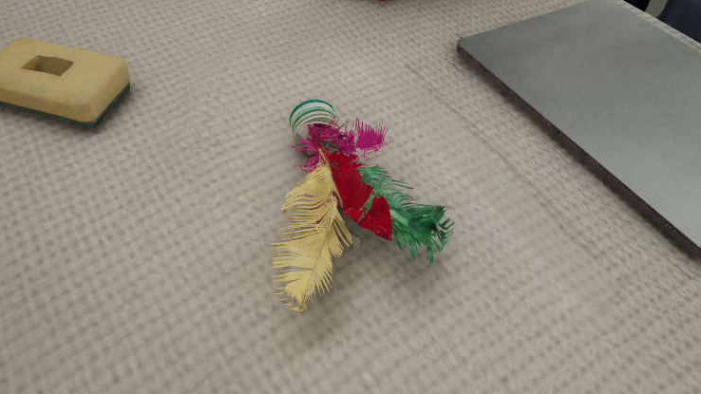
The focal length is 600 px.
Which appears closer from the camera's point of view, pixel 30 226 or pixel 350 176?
pixel 350 176

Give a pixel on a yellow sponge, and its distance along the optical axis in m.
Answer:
[31,63], 0.516 m

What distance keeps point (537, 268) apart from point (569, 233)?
0.046 meters

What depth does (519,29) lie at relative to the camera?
608 millimetres

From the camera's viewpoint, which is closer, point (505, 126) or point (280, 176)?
point (280, 176)

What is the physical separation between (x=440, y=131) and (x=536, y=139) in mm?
83

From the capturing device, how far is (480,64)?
0.567 metres

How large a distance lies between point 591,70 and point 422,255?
0.273 m

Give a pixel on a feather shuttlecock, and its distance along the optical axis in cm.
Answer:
(323, 130), 45.7 cm

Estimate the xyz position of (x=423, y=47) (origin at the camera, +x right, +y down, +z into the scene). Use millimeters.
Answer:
(74, -152, 606)

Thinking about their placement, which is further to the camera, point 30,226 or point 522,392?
point 30,226

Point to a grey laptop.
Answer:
[596, 100]

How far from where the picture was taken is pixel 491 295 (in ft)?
1.333

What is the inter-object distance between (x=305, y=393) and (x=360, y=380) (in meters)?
0.034

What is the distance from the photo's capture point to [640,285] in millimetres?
416

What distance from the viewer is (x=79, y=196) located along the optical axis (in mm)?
454

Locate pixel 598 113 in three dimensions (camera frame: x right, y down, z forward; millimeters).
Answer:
(215, -72, 517)

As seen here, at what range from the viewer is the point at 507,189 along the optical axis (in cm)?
47.4

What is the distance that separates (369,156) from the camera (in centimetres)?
49.4

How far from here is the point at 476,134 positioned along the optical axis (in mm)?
517
